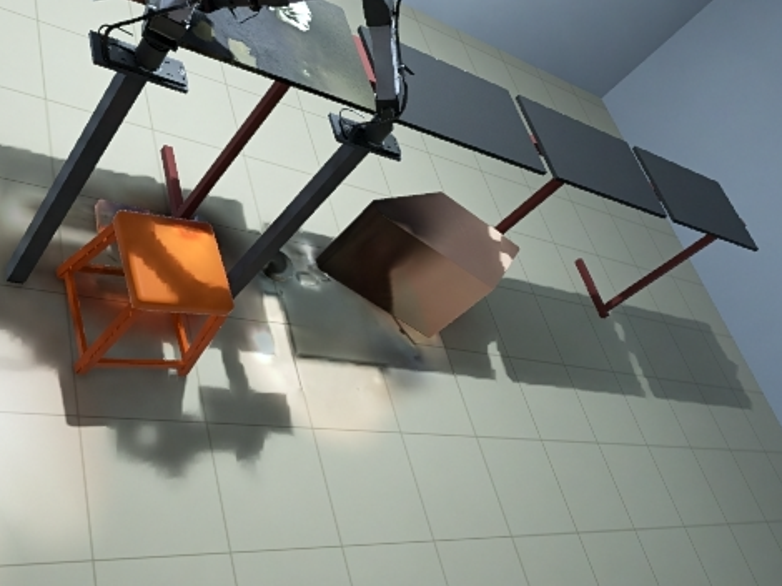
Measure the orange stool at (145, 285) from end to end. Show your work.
Real span ~ 45.7 cm
Endpoints: (144, 367), (146, 213)
Span in the image = sqrt((146 - 144)**2 + (367 - 213)**2) = 154 px
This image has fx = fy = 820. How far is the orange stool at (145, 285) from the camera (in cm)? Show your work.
Distance = focal length * real span / span in the image = 820 * 45.7 / 154 = 243.3 cm
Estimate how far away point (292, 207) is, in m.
2.423
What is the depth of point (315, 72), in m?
2.271
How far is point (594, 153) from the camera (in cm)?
318.4
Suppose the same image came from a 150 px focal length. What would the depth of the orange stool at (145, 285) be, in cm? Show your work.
Distance = focal length * real span / span in the image = 150 * 45.7 / 154 = 44.5 cm
